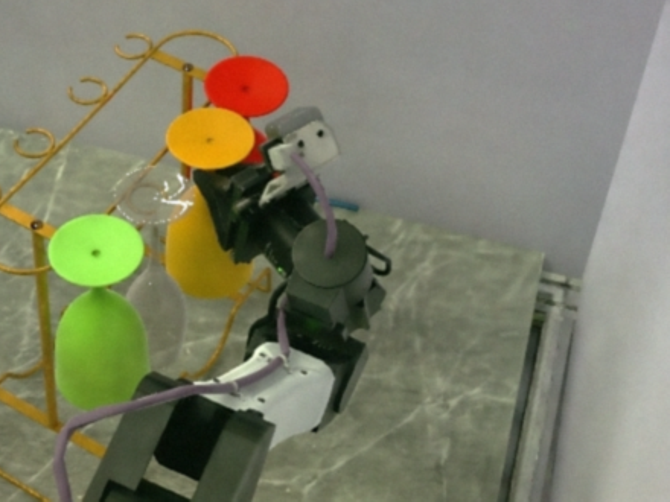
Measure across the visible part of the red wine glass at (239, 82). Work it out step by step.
True size ≈ 7.6 cm
Endpoints: (210, 68), (283, 104)
Apparent size = √((283 − 210)² + (104 − 68)²) = 81 px
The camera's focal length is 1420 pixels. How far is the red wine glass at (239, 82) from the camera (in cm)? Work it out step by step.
Depth = focal length × true size / apparent size = 1420 × 7.6 / 81 = 133.2 cm
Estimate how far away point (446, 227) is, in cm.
162.0
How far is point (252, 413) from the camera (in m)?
0.914
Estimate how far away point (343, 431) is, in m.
1.427
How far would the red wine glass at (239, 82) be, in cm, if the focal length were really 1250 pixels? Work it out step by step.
Depth = focal length × true size / apparent size = 1250 × 7.6 / 81 = 117.3 cm
